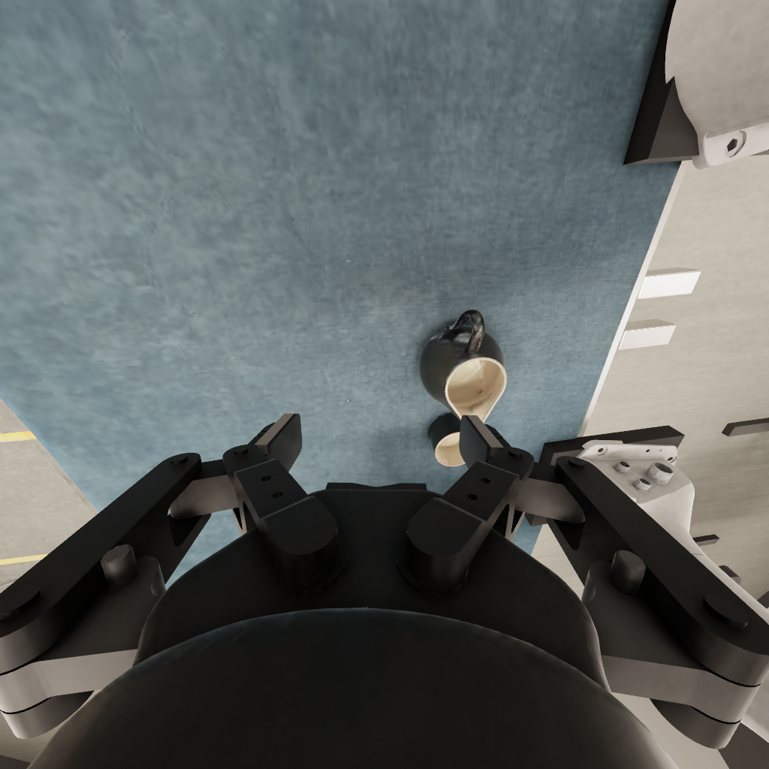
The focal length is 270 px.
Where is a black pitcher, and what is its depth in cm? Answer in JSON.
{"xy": [466, 369], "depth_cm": 32.9}
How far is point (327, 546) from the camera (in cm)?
5.3
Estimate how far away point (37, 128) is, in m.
0.197
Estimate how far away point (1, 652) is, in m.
0.044
